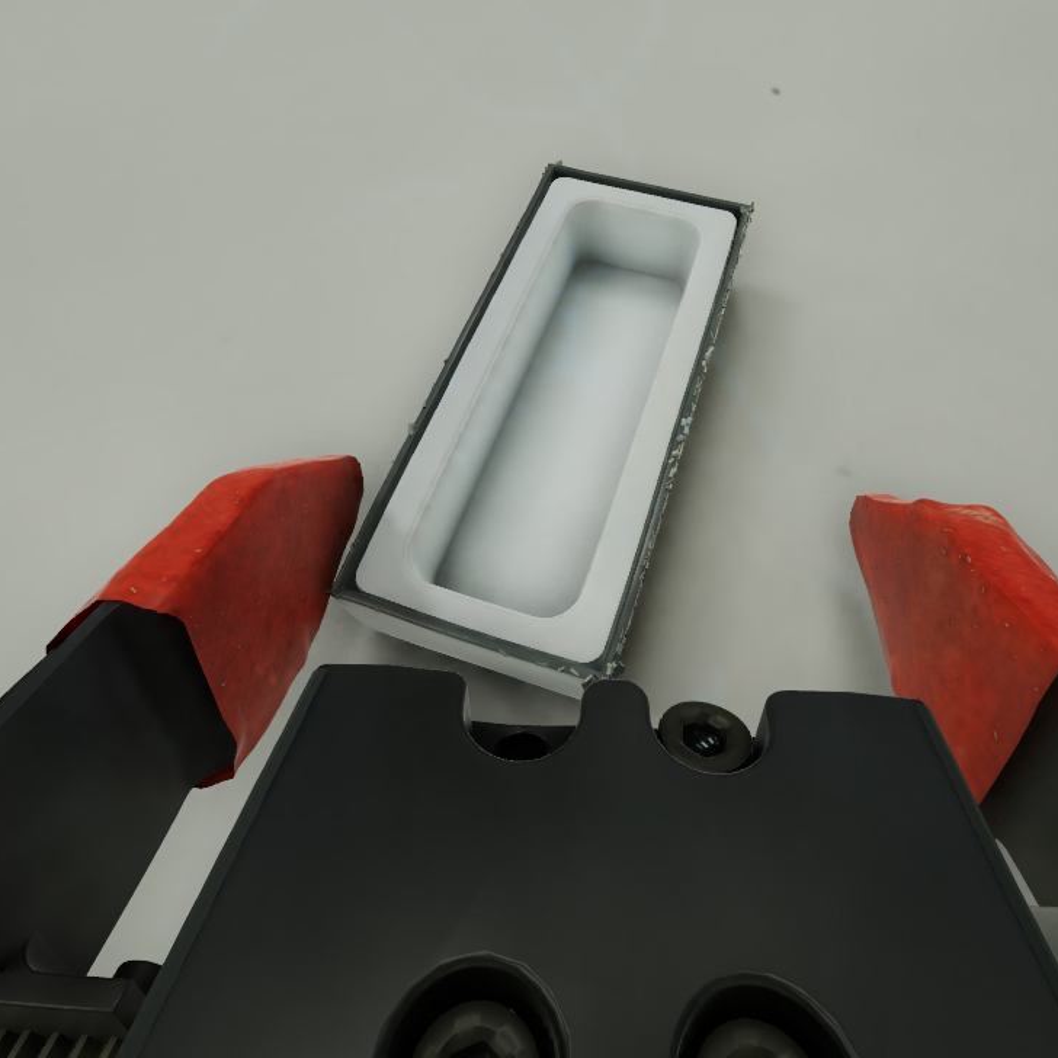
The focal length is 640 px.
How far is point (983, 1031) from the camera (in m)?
0.02
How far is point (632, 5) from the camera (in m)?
0.21
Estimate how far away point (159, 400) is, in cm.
14.4
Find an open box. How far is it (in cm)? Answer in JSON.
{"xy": [634, 278], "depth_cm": 15.2}
